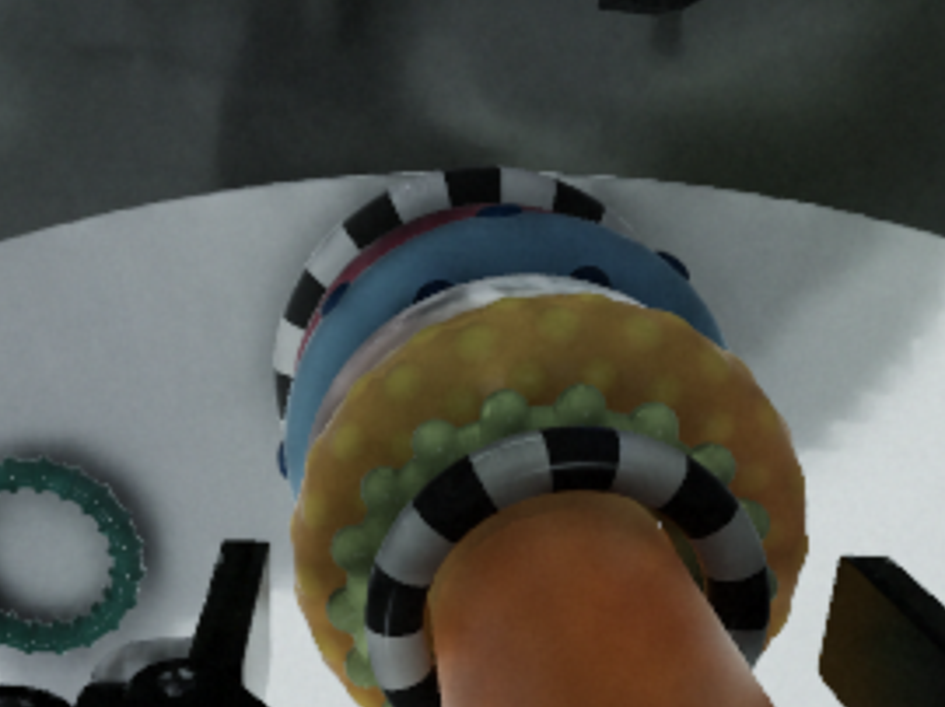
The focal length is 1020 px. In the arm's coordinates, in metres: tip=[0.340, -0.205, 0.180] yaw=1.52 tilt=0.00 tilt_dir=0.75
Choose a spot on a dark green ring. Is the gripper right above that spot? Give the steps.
Dark green ring: at (71, 488)
Going straight down, the gripper lands at: (475, 406)
Gap right in the image ≈ -0.109 m
Gap up in the image ≈ -0.032 m
Image right, in the arm's axes = (cos(yaw), sin(yaw)) = (cos(1.52), sin(1.52)) = (0.051, 0.999)
Image up, in the arm's axes = (-sin(yaw), cos(yaw)) = (-0.999, 0.051)
Move = gap right × image right + gap up × image up = -0.109 × (0.051, 0.999) + (-0.032) × (-0.999, 0.051) = (0.026, -0.111) m
Goal = tip + move = (0.340, -0.205) + (0.026, -0.111) = (0.366, -0.316) m
Distance to move = √(0.026² + (-0.111)²) = 0.114 m
Lined up (within 0.02 m)? 0.114 ≥ 0.02, so no
